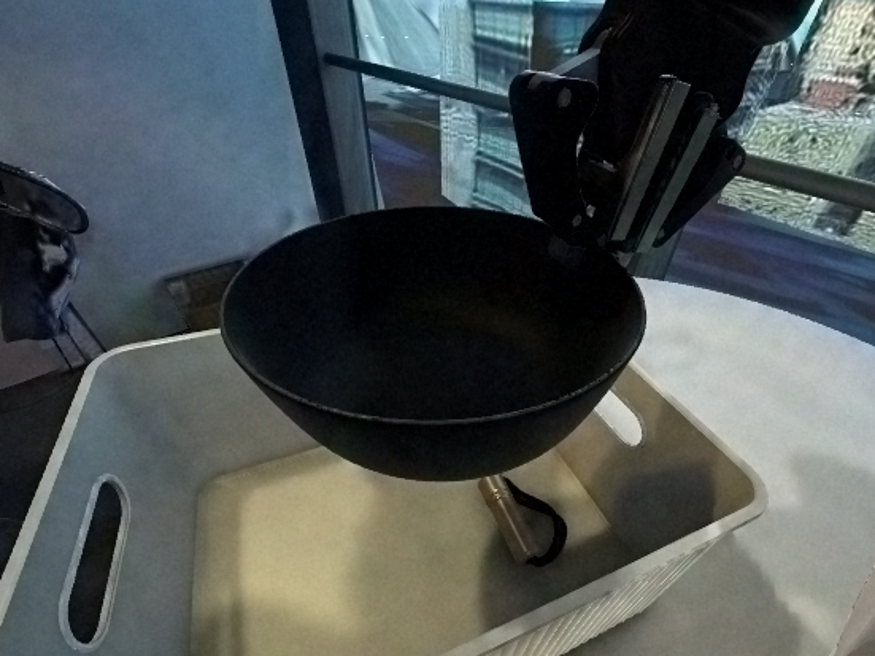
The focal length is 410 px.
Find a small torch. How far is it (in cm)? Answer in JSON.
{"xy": [523, 545], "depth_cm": 35.1}
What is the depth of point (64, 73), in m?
1.194
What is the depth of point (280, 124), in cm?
161.1
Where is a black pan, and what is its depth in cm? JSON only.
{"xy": [366, 318], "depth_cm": 24.8}
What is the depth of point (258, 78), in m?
1.489
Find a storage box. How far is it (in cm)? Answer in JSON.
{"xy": [326, 588], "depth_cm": 34.4}
